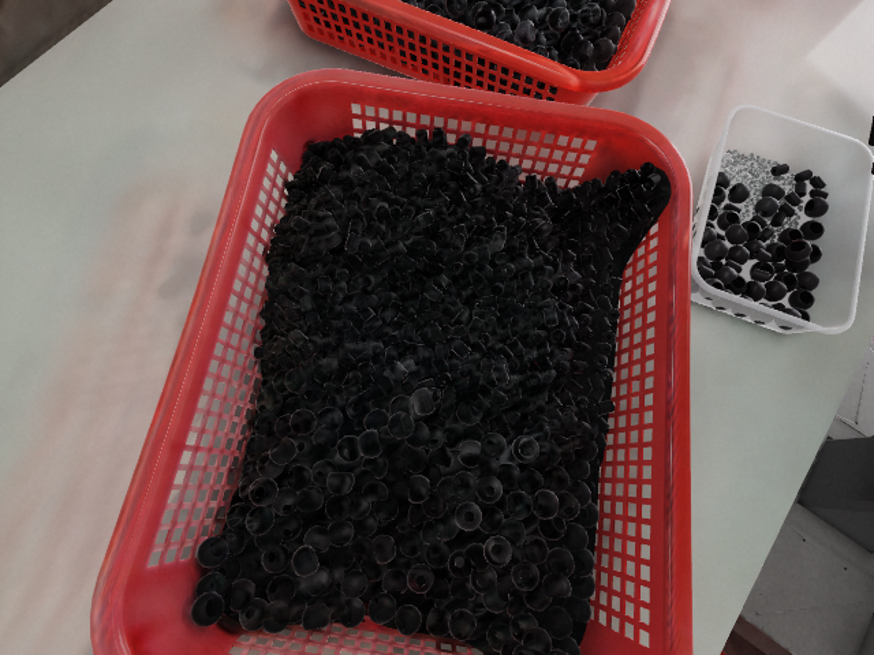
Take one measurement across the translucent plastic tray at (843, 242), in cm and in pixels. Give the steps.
Actual span ≈ 18.2 cm
Edge pixels: (766, 327), (794, 118)
Apparent span = √((794 - 766)² + (327 - 118)²) = 211 px
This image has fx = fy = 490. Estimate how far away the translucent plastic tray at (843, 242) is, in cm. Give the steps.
Depth = focal length × actual span / apparent span = 490 × 18.2 / 211 = 42.3 cm
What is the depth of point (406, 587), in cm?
32.6
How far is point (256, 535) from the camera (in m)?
0.317
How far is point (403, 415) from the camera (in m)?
0.322
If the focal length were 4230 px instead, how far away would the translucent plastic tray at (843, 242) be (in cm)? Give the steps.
Depth = focal length × actual span / apparent span = 4230 × 18.2 / 211 = 364.9 cm
